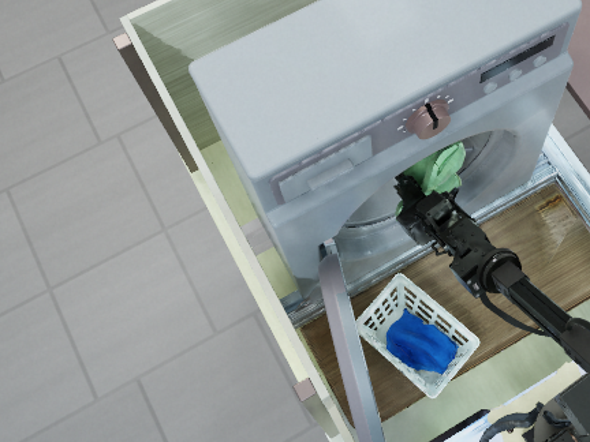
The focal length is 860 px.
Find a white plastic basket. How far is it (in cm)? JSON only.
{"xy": [368, 313], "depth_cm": 116.9}
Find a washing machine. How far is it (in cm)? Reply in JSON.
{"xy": [392, 57], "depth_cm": 84.4}
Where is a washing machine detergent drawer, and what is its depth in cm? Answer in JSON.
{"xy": [342, 164], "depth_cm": 85.2}
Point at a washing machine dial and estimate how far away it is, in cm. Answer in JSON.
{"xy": [430, 123], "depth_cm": 85.5}
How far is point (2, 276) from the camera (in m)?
2.125
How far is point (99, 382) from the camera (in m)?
2.023
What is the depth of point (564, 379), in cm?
108.9
